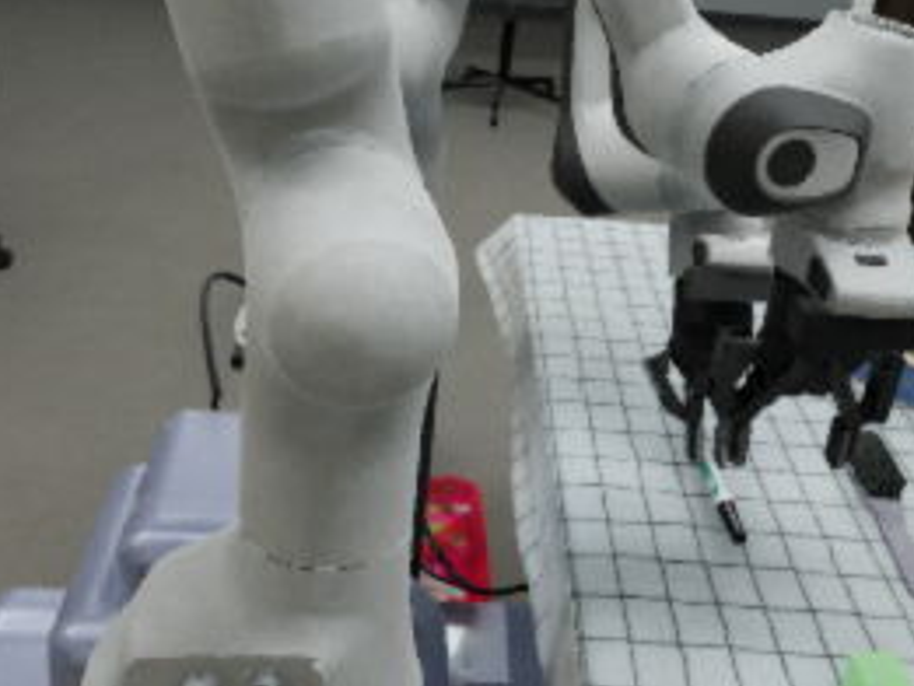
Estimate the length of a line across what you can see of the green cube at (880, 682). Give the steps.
Real size ≈ 4.4 cm
Edges: (843, 682), (910, 682)
Apparent size = 910 - 843 = 67 px
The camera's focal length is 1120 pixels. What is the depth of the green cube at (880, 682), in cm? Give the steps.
Distance = focal length × real size / apparent size = 1120 × 4.4 / 67 = 73.6 cm
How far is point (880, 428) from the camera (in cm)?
116.0
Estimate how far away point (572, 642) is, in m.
0.850
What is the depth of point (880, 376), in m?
0.829
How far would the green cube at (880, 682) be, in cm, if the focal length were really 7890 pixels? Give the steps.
Distance = focal length × real size / apparent size = 7890 × 4.4 / 67 = 518.1 cm
